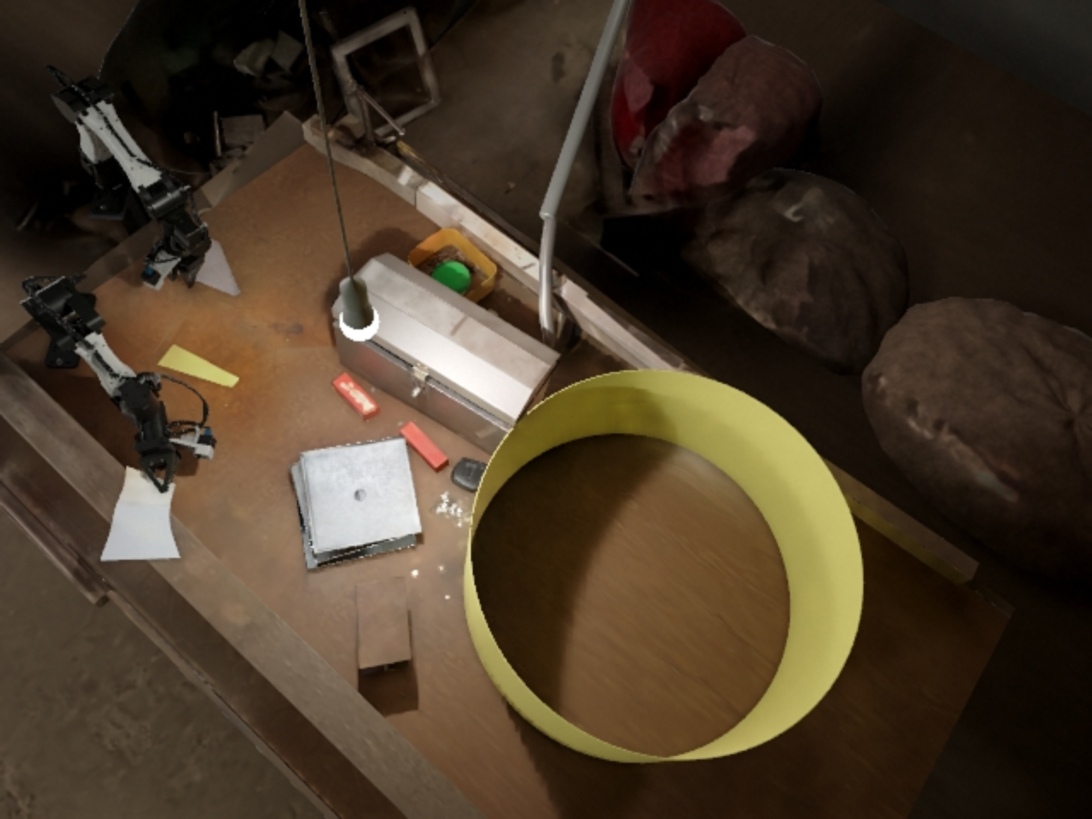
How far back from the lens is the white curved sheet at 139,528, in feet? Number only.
5.1
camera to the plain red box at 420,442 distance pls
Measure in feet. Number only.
5.8
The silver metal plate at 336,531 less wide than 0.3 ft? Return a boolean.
false
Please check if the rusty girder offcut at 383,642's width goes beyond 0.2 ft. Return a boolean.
true
